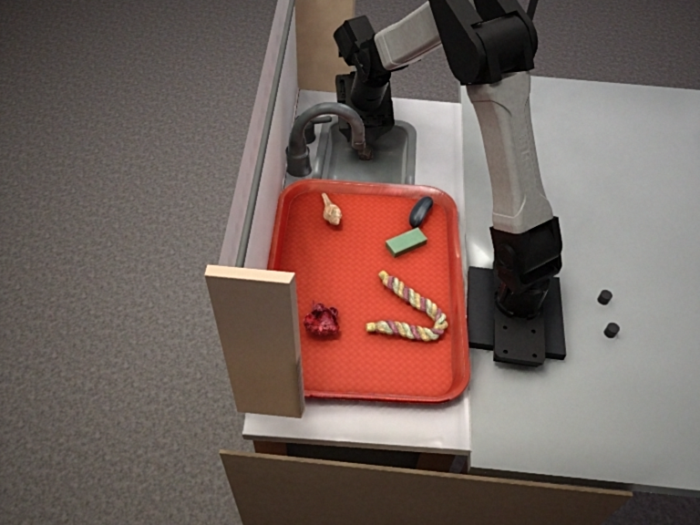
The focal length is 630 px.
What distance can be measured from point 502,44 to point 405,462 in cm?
60.4

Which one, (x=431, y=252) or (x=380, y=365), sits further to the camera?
(x=431, y=252)

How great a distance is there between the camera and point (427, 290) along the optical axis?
0.966m

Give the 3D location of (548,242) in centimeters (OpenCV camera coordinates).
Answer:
(26.1, -2.6, 83.2)

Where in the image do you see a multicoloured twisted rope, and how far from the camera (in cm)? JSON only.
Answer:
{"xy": [428, 336], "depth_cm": 90.0}

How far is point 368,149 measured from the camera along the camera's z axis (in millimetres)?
1227

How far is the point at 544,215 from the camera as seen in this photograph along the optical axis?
2.696 feet

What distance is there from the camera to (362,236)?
3.376ft

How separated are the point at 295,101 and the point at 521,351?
671 millimetres

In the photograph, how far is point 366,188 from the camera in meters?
1.084

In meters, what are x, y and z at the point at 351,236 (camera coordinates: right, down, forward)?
(0.002, -0.042, 1.028)

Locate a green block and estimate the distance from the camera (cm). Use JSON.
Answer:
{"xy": [415, 236], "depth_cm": 101.4}

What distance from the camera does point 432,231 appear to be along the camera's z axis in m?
1.042

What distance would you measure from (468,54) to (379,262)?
366mm

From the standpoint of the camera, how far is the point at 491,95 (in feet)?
2.468

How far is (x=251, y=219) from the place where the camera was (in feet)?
2.250

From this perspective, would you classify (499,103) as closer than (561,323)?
Yes

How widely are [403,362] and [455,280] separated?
0.535ft

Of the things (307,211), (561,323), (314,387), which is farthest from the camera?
(307,211)
